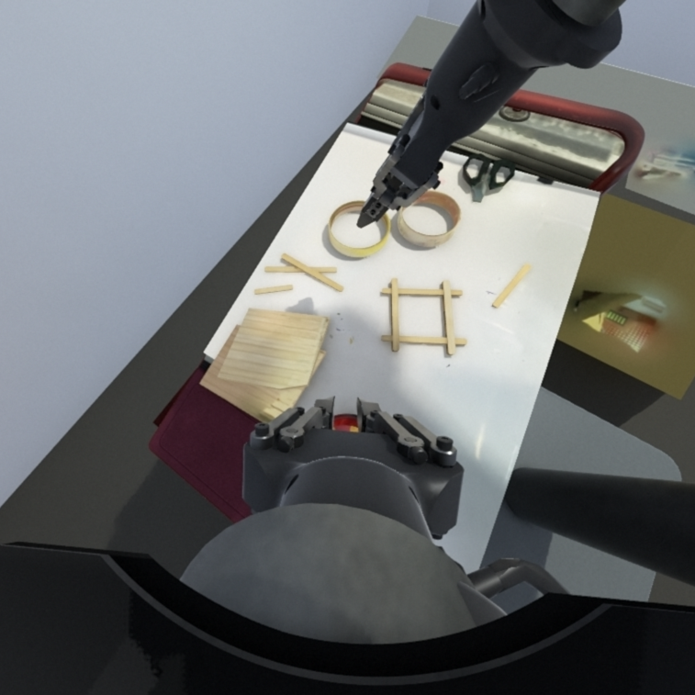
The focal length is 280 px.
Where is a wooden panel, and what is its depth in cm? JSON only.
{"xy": [263, 340], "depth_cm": 38.3}
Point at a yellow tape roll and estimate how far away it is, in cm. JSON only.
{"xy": [352, 204], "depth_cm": 45.3}
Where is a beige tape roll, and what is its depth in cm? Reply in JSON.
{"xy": [433, 196], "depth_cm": 44.8}
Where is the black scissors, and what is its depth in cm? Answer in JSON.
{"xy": [477, 183], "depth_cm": 45.7}
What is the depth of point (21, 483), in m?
1.048
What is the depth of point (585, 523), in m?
0.477
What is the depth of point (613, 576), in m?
0.640
